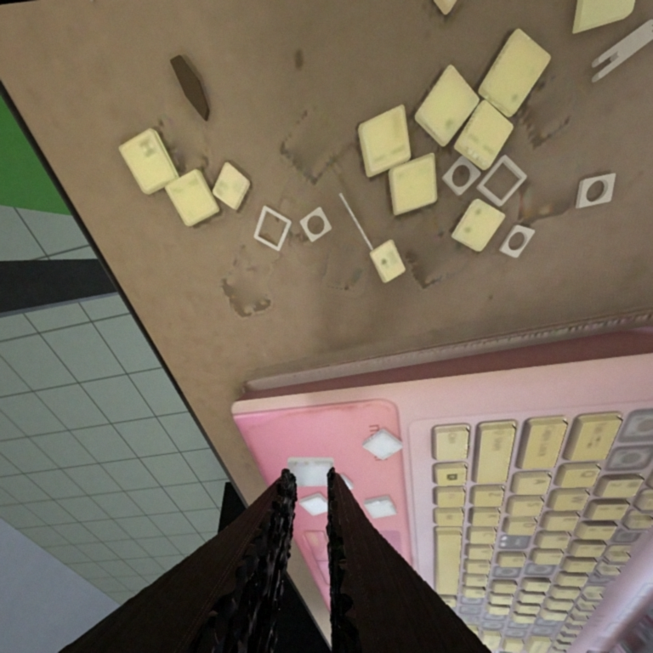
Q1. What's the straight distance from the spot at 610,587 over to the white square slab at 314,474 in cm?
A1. 23.2 centimeters

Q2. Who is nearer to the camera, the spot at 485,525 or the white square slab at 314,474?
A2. the white square slab at 314,474

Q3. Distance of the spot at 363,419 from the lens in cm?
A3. 9.1 centimeters

